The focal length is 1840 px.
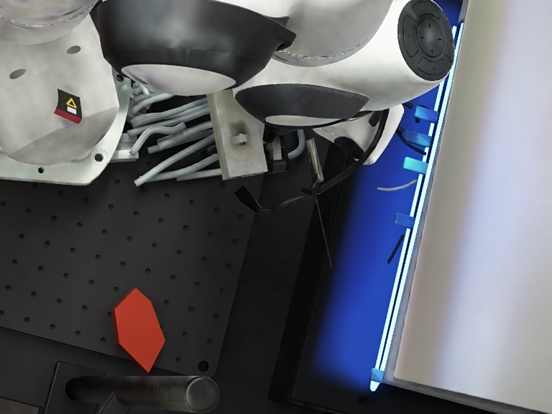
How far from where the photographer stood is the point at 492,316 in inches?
68.38

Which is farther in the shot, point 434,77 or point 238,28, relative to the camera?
point 434,77

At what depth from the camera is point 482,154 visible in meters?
1.751

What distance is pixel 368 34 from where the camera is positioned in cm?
122.2

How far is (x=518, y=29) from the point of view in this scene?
177.3cm

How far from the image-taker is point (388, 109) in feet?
5.294

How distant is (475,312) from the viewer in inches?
68.24

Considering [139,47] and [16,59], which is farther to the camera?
[16,59]

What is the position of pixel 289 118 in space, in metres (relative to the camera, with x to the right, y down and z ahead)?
(0.011, -0.071, 1.493)

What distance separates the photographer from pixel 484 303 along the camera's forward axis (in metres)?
1.736

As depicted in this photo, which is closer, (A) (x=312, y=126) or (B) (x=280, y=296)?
(A) (x=312, y=126)

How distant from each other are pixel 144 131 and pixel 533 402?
450 mm

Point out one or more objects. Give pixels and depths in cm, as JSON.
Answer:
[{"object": "coiled grey cable", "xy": [186, 112], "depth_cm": 178.7}]

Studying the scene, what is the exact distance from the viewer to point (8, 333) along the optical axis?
1.764 meters

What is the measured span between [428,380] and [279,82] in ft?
1.294

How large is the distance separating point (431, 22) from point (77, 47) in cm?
30.1

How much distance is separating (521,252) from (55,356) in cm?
45.7

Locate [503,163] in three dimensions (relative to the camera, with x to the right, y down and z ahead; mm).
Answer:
(216, -41, 1755)
